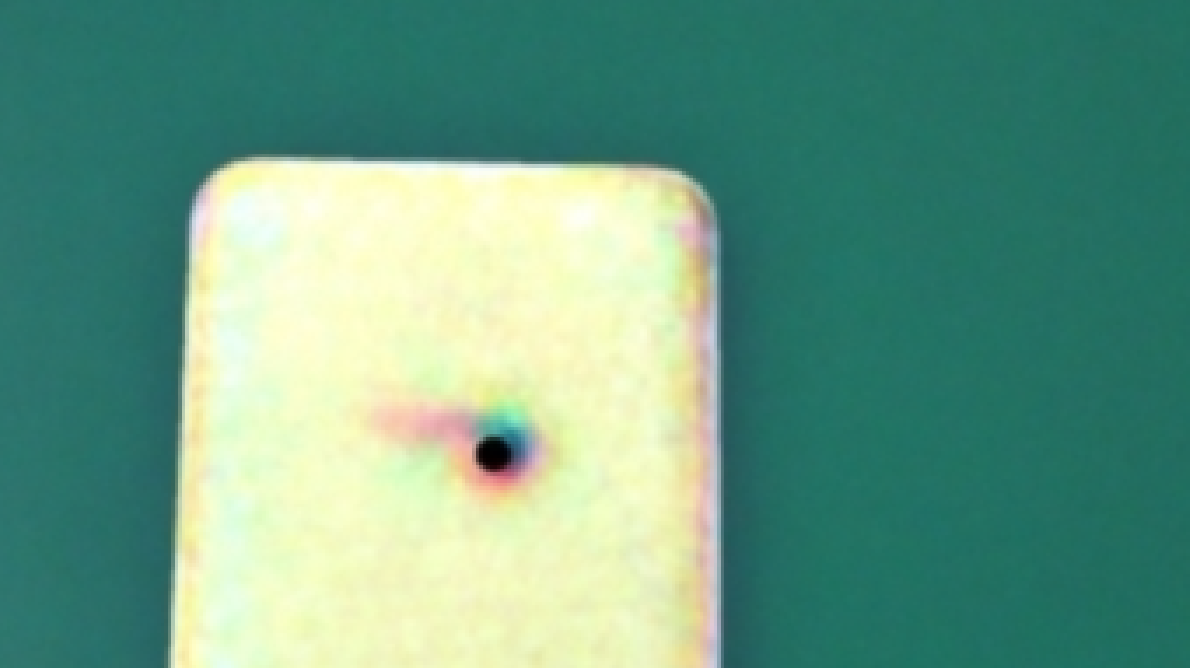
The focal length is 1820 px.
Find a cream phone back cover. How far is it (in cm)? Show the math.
Location: (463, 431)
Edges: (171, 605), (721, 605)
Size in the image = 721 - 171 = 550 px
Physical size ~ 4.9 cm
Distance from the camera = focal length * physical size / size in the image = 1820 * 4.9 / 550 = 16.2 cm
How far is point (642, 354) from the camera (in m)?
0.17
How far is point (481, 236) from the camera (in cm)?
16.9
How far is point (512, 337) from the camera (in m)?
0.17
